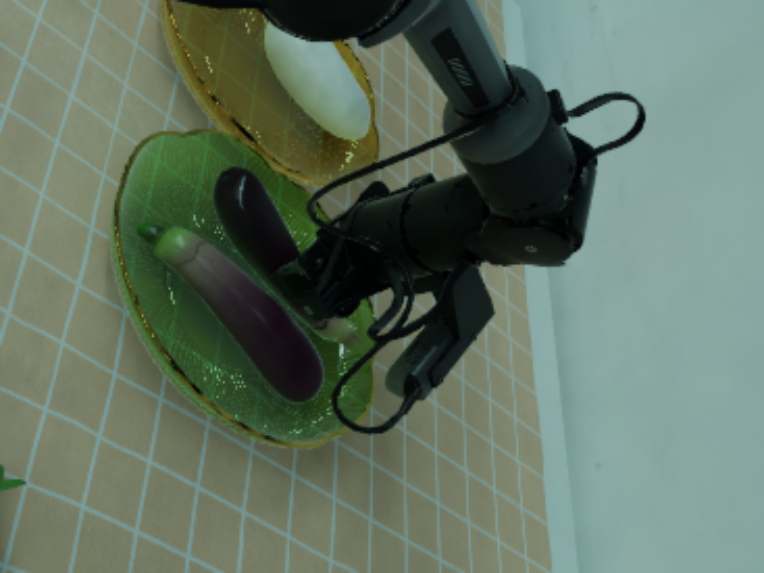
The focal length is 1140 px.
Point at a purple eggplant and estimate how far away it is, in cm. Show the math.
Pixel: (219, 282)
Endpoints: (172, 227), (317, 393)
Apparent span = √((317 - 172)² + (393 - 227)²) = 220 px
Actual span ≈ 15.2 cm
Depth = focal length · actual span / apparent span = 1140 · 15.2 / 220 = 78.8 cm
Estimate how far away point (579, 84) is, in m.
1.44
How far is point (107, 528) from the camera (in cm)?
66.0
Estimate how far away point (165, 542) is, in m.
0.69
